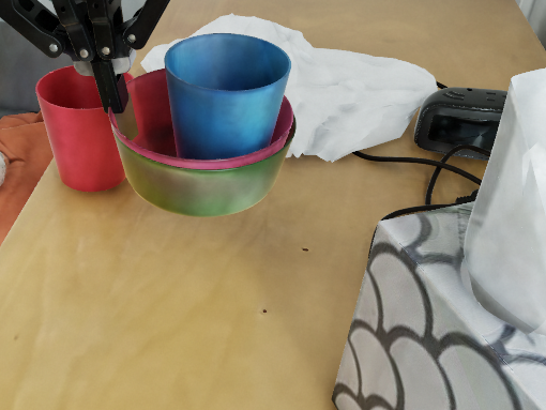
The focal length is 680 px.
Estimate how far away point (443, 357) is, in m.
0.28
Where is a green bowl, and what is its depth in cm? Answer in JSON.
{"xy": [167, 185], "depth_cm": 41.1}
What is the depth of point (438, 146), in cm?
59.7
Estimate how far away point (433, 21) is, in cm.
84.3
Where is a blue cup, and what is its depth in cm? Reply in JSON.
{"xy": [237, 85], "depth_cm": 45.6}
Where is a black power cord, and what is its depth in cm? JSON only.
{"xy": [413, 209], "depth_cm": 52.3}
